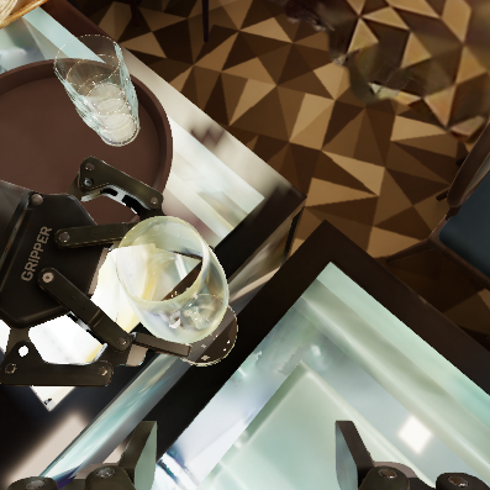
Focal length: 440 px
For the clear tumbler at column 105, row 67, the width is 8.3 centimeters.
